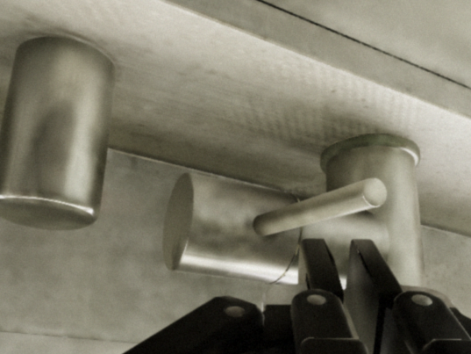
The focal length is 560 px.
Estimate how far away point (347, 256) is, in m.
0.257
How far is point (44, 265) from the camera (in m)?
0.276
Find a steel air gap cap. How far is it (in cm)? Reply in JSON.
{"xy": [80, 94], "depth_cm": 21.6}
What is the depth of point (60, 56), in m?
0.217
